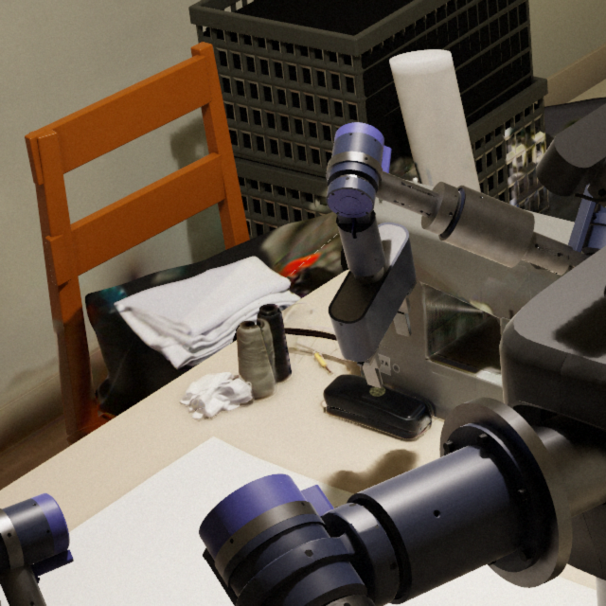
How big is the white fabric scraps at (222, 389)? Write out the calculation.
Physical span ≈ 8.2 cm
Endpoints: (189, 407), (242, 380)
Span in the image = √((242 - 189)² + (407 - 380)²) = 59 px
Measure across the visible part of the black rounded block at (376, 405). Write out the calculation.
Physical span ≈ 16.1 cm
Endpoints: (324, 389), (431, 422)
Span in the image = √((431 - 324)² + (422 - 389)²) = 112 px
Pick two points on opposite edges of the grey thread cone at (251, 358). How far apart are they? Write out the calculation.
Physical span ≈ 11.6 cm
Endpoints: (240, 322), (263, 399)
Span in the image = √((263 - 240)² + (399 - 322)²) = 80 px
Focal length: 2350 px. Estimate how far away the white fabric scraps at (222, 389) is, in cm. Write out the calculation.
Depth = focal length · physical span / span in the image = 2350 · 8.2 / 59 = 326.6 cm
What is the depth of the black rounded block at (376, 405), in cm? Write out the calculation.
Depth = focal length · physical span / span in the image = 2350 · 16.1 / 112 = 337.8 cm
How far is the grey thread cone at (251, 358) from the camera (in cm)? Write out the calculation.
Depth = focal length · physical span / span in the image = 2350 · 11.6 / 80 = 340.8 cm
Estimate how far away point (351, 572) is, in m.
1.959
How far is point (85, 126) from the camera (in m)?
3.738
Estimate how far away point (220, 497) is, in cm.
307.2
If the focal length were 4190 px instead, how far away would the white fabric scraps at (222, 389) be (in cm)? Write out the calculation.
Depth = focal length · physical span / span in the image = 4190 · 8.2 / 59 = 582.3 cm
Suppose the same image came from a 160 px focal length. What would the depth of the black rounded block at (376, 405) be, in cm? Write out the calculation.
Depth = focal length · physical span / span in the image = 160 · 16.1 / 112 = 23.0 cm
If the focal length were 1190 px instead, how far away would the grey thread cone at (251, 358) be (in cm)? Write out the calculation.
Depth = focal length · physical span / span in the image = 1190 · 11.6 / 80 = 172.6 cm
